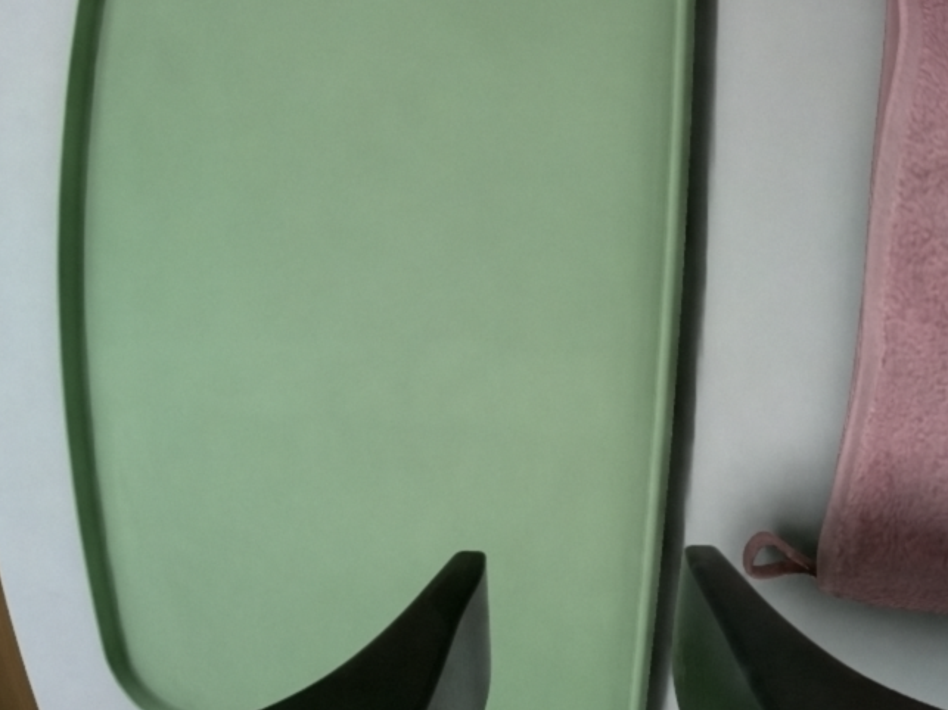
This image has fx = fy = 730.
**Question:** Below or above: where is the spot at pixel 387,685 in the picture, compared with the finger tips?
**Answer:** below

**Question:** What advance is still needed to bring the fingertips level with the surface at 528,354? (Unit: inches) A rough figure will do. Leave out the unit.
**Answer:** 4

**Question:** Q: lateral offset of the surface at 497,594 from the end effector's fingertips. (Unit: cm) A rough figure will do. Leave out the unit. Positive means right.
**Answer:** -3

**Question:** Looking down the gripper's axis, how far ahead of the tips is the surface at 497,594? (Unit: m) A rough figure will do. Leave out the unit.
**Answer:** 0.10

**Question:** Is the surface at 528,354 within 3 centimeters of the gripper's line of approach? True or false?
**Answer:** true

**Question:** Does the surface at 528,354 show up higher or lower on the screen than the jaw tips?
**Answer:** higher

